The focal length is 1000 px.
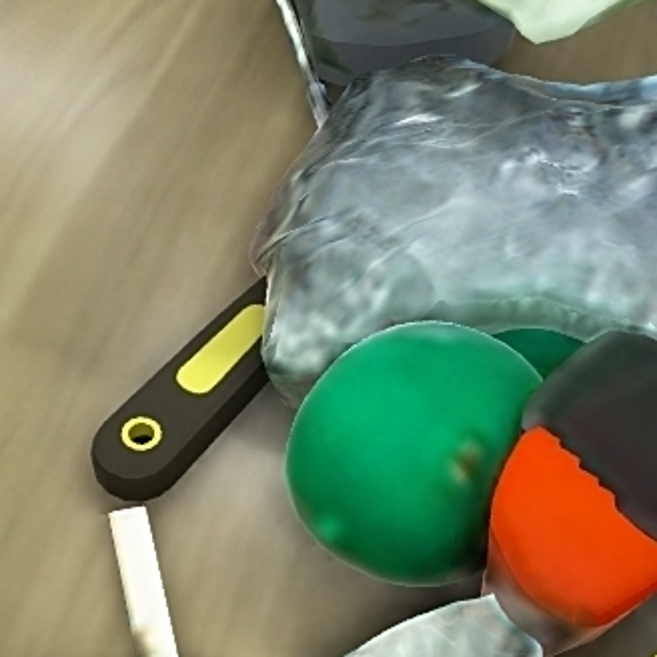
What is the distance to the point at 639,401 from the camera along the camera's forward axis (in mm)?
250

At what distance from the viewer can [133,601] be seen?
25.9cm

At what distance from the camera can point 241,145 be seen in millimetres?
387

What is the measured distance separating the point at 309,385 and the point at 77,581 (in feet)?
0.287

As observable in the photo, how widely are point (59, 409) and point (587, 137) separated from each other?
18.0cm

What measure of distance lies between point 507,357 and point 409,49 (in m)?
0.168

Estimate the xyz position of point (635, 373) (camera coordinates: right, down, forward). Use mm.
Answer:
(75, 12, 256)

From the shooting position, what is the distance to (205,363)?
0.302m

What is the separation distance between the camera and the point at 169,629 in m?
0.255

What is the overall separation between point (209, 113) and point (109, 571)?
0.196 metres

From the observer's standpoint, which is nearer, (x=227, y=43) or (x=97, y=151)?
(x=97, y=151)

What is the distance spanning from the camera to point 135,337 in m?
0.324

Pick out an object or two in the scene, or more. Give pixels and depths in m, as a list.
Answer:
- small white bar (141, 567): 0.266 m

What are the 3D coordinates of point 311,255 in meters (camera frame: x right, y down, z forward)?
(-0.006, -0.021, 0.306)

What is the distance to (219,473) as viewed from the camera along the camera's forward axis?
29.2 centimetres

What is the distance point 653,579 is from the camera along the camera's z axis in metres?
0.227
